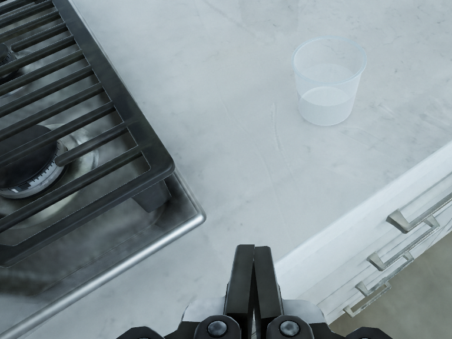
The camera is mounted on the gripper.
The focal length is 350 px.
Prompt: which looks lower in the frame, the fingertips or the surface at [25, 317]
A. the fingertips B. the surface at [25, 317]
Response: B.

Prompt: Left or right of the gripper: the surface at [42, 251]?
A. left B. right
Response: A.

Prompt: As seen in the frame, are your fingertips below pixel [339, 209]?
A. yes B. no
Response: A.

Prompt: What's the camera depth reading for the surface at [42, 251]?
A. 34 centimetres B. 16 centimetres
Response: A.

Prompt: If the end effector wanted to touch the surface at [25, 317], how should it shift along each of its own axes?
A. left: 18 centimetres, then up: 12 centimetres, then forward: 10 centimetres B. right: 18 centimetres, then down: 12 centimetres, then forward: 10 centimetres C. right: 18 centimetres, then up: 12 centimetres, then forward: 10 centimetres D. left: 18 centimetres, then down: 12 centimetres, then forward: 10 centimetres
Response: D.

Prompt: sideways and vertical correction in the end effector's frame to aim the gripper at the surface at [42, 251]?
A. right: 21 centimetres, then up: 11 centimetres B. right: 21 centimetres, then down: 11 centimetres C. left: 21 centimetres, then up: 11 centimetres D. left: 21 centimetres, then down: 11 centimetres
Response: D.

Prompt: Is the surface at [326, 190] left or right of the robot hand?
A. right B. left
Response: A.

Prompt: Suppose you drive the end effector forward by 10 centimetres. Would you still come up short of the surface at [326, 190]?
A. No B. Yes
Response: B.

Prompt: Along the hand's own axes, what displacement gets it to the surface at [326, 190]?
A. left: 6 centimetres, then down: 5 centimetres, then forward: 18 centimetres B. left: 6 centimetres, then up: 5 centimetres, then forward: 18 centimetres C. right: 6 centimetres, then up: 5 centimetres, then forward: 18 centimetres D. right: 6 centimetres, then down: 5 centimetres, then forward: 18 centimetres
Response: D.

